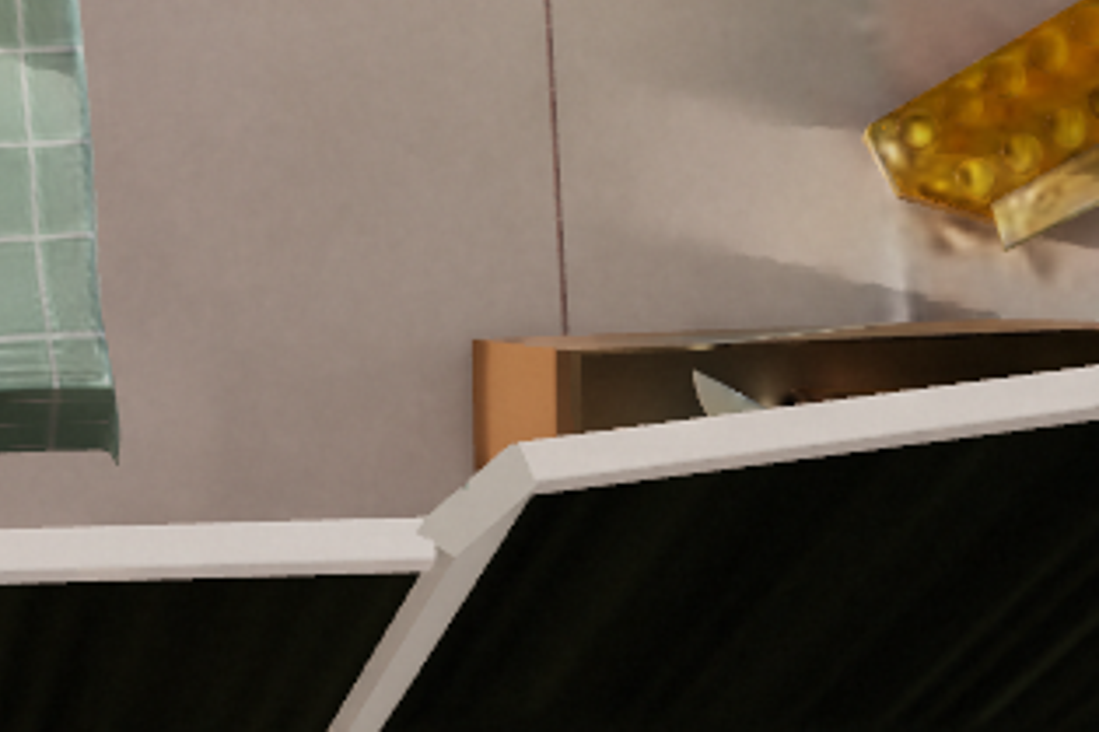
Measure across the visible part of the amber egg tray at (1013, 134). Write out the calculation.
Real span ≈ 11.1 cm
Edge pixels: (976, 60), (1070, 220)
Span in pixels = √((1070 - 976)² + (220 - 60)²) = 186 px
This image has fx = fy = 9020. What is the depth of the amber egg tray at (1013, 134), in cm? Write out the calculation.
Depth = focal length × real span / span in pixels = 9020 × 11.1 / 186 = 538.3 cm
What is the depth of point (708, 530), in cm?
356.0
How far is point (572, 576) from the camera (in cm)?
363.9
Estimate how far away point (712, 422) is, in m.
3.33
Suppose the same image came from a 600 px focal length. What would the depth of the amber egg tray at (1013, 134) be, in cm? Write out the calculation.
Depth = focal length × real span / span in pixels = 600 × 11.1 / 186 = 35.8 cm
